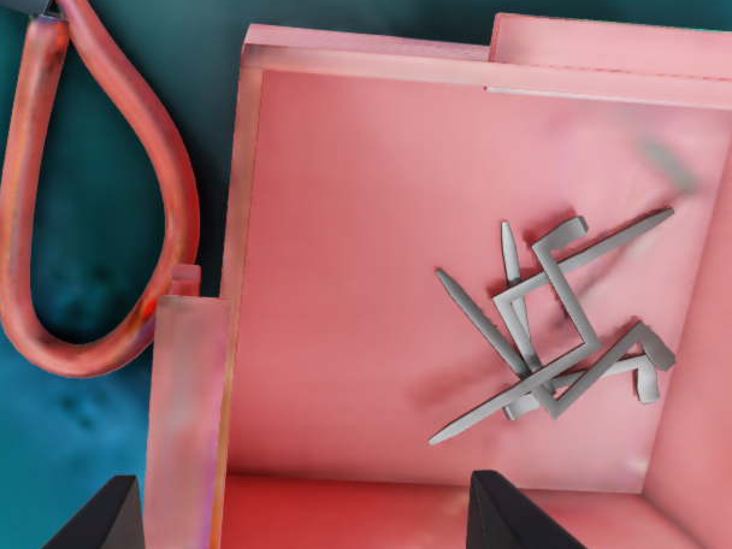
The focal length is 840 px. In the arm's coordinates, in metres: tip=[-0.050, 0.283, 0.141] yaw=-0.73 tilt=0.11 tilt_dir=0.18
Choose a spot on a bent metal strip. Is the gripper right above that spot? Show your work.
Bent metal strip: at (565, 232)
Going straight down, the gripper lands at: (268, 265)
Error right in the picture ~ 0.062 m
Error up in the picture ~ 0.007 m
Picture right, in the arm's axes = (cos(yaw), sin(yaw)) = (cos(-0.73), sin(-0.73)) = (0.745, -0.667)
Picture up, in the arm's axes = (-sin(yaw), cos(yaw)) = (0.667, 0.745)
Move = error right * picture right + error up * picture up = 0.062 * (0.745, -0.667) + 0.007 * (0.667, 0.745) = (0.051, -0.036) m
Target = tip + move = (-0.050, 0.283) + (0.051, -0.036) = (0.001, 0.247) m
Distance to move = sqrt(0.051**2 + (-0.036)**2) = 0.062 m
Lined up (within 0.02 m)? 0.062 >= 0.02, so no
